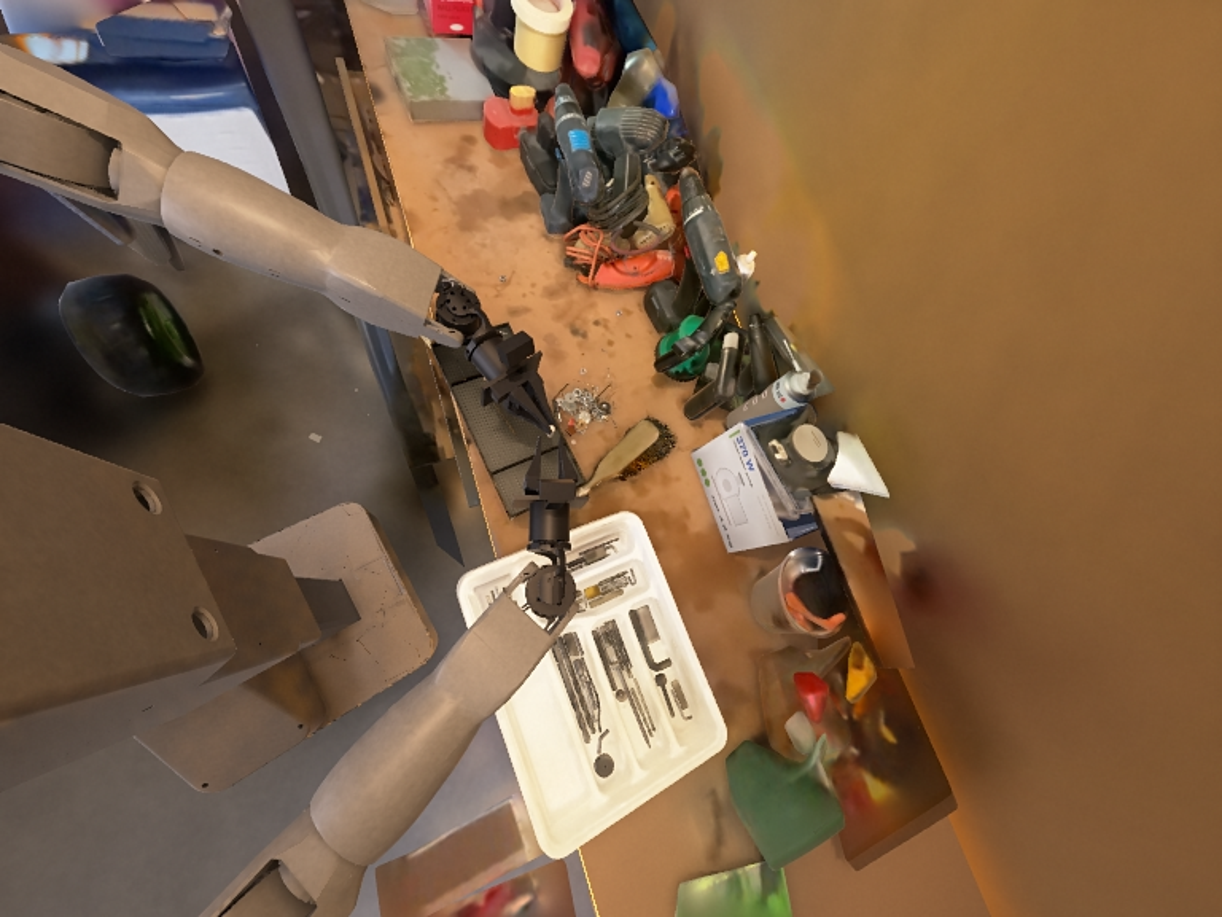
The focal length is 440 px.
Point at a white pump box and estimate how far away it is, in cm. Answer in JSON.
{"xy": [748, 499], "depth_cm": 76.5}
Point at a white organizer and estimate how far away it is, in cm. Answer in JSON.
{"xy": [552, 803], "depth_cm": 65.9}
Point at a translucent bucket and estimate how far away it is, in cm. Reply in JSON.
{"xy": [805, 572], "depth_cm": 77.6}
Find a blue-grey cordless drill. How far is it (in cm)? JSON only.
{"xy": [579, 147], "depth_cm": 78.6}
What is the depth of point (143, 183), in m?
0.462
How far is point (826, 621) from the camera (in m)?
0.716
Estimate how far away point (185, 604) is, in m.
0.352
